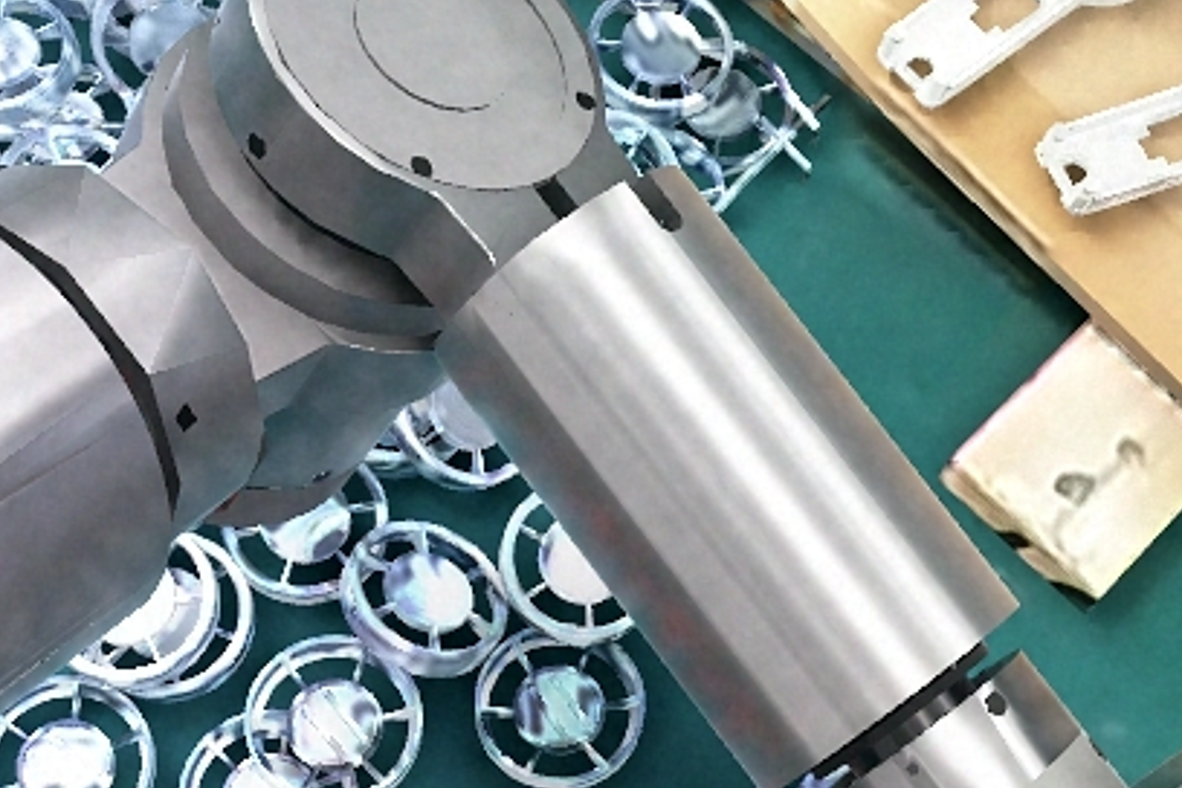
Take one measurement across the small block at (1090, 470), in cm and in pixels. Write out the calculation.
True size ≈ 5.0 cm
Endpoints: (1011, 394), (1158, 534)
Size in pixels = √((1158 - 1011)² + (534 - 394)²) = 203 px
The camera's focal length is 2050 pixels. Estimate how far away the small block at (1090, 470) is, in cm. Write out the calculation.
Depth = focal length · true size / size in pixels = 2050 · 5.0 / 203 = 50.5 cm
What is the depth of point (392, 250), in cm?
32.3
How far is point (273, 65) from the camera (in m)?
0.31
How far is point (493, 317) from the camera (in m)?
0.31
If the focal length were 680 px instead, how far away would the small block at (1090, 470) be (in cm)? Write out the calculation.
Depth = focal length · true size / size in pixels = 680 · 5.0 / 203 = 16.7 cm
